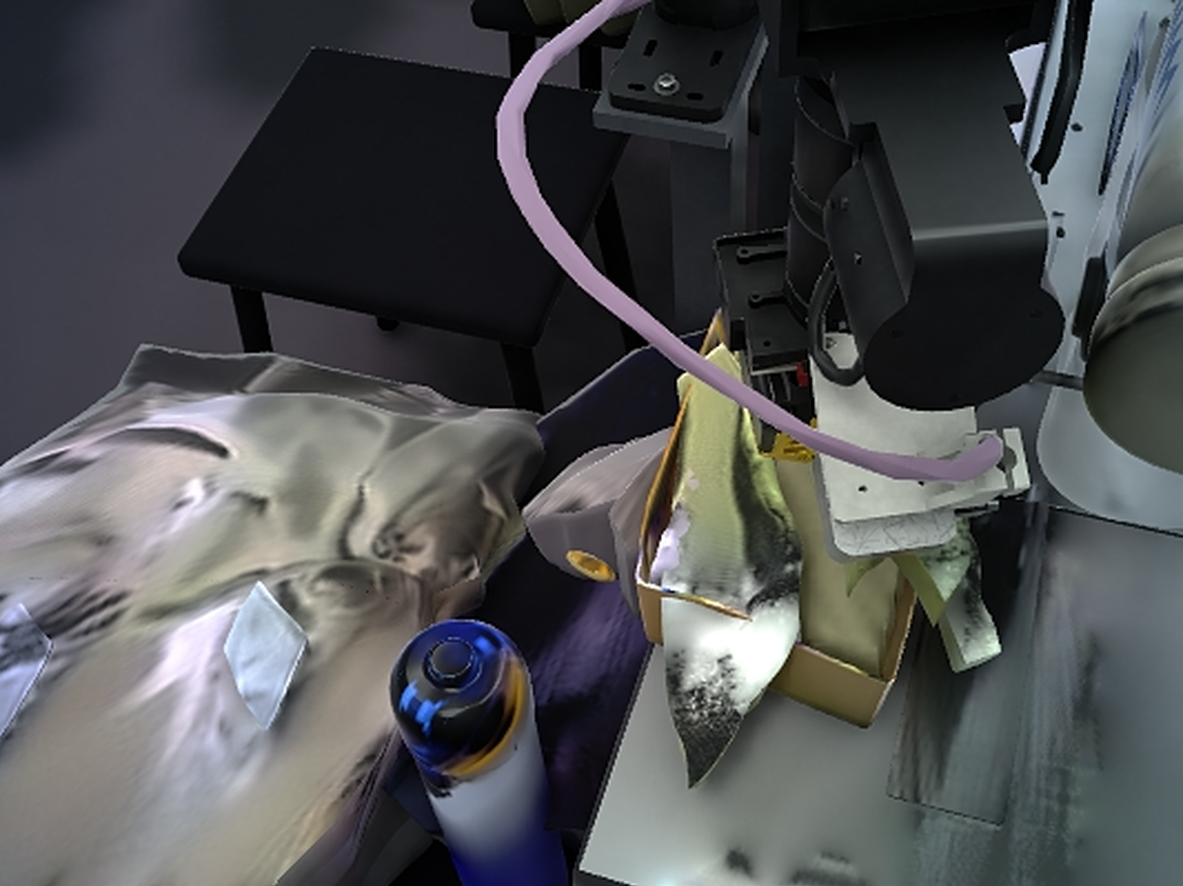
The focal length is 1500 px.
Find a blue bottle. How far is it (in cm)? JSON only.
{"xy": [484, 782], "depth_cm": 79.0}
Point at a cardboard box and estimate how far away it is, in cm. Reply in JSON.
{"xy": [820, 671], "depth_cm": 63.4}
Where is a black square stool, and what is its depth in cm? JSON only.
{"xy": [405, 149], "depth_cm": 137.4}
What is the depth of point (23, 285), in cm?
188.9
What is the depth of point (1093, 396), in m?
0.555
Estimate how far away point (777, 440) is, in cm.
57.4
